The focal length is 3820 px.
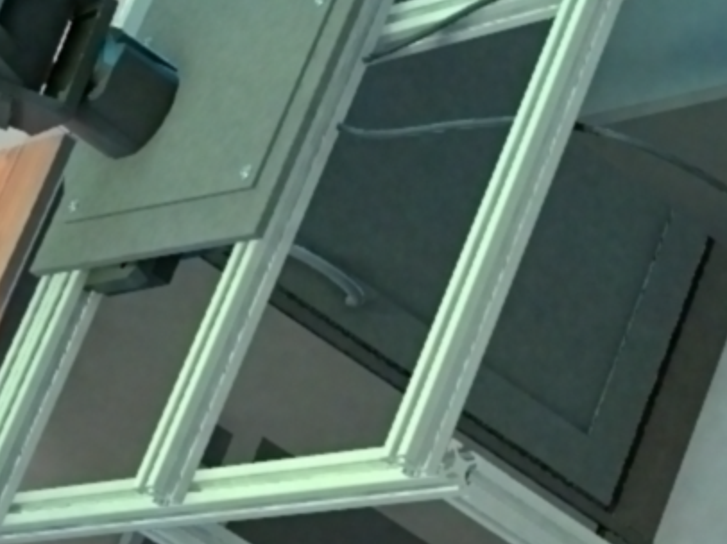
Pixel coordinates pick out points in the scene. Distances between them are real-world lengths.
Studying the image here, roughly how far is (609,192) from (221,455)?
378mm

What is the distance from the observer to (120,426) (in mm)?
2380

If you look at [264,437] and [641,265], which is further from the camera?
[641,265]

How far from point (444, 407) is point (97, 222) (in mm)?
395

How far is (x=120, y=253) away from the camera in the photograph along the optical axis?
2046 millimetres

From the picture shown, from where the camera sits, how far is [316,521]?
8.065 ft

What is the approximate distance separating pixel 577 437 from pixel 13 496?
2.079 feet

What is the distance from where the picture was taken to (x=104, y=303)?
2.383 m

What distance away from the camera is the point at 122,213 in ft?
6.788

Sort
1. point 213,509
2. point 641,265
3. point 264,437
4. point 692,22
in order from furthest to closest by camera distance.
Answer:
point 641,265
point 264,437
point 692,22
point 213,509

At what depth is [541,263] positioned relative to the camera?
2.592m

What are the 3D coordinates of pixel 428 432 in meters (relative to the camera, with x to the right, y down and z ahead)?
(0.030, 0.073, 1.743)

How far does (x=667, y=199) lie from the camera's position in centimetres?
215.4

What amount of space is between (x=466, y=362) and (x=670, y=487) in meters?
0.908

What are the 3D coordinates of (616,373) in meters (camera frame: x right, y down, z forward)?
(0.174, 0.069, 2.617)

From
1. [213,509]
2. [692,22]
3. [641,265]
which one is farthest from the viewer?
[641,265]

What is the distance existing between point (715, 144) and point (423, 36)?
7.64 inches

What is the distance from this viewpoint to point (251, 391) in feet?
8.007

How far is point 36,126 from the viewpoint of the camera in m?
2.072

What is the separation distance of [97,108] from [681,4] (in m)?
0.324

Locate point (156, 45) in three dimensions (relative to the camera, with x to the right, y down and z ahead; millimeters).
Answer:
(-116, -127, 2140)

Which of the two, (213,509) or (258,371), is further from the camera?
(258,371)
